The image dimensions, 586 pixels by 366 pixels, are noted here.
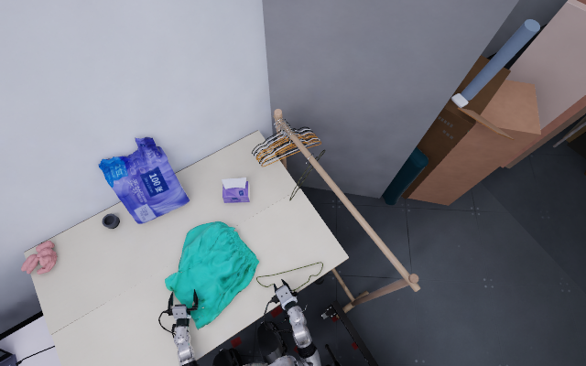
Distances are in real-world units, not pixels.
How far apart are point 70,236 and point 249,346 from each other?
1.185 m

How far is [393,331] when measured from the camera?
2.062m

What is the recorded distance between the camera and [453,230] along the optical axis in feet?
7.656

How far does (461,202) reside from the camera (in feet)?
7.935

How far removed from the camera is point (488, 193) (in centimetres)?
245.1

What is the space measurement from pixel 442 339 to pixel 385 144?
4.241ft

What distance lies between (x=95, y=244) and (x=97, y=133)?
0.586 metres

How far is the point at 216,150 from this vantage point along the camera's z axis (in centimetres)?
167.5

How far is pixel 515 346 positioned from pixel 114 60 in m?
2.579

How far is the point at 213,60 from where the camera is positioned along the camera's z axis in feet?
3.918

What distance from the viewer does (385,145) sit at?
5.826 feet

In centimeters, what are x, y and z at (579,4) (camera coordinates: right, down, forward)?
(130.9, -81.9, 150.8)

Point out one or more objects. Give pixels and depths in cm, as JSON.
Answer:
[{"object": "small purple tissue pack", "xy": [236, 192], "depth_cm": 152.0}, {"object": "pink cloth", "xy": [42, 249], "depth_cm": 142.2}, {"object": "wooden clothes rack", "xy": [412, 283], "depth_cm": 111.5}, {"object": "large purple tissue package", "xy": [156, 195], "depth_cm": 142.1}, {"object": "green shorts", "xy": [218, 280], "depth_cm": 139.5}]

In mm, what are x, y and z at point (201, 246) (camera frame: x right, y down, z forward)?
(-394, 275, 1426)

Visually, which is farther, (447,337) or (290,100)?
(447,337)

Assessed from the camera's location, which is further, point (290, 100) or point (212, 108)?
point (290, 100)

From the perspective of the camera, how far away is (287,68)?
4.483 ft

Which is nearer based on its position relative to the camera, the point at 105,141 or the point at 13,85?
the point at 13,85
